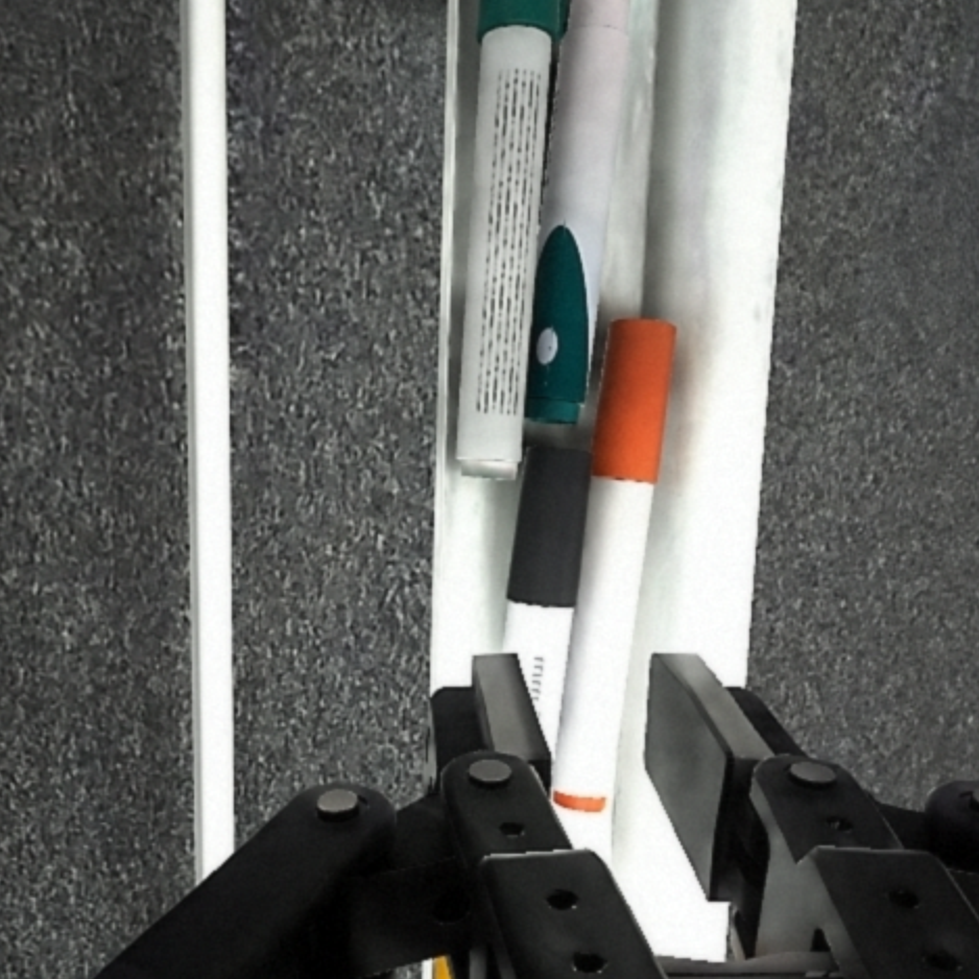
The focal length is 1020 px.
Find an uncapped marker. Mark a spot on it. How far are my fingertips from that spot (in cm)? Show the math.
Where the fingertips would meet: at (581, 707), depth ≈ 16.7 cm
Uncapped marker: at (589, 67), depth ≈ 25.2 cm
Forward = object depth - fingertip depth = 25.2 - 16.7 = 8.5 cm
Right of the fingertips ≈ 1.9 cm
Down from the fingertips ≈ -15.2 cm
Straight-line distance = √(forward² + right² + down²) = √(8.5² + 1.9² + (-15.2)²) = 17.5 cm
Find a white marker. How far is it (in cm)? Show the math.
Pixel: (510, 124)
Edges: (489, 478), (517, 25)
Span in pixels = √((517 - 489)² + (478 - 25)²) = 454 px
Actual span ≈ 10.7 cm
Distance = focal length × actual span / span in pixels = 1020 × 10.7 / 454 = 24.0 cm
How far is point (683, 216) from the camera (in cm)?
27.8
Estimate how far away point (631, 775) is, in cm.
31.3
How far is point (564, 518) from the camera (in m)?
0.267
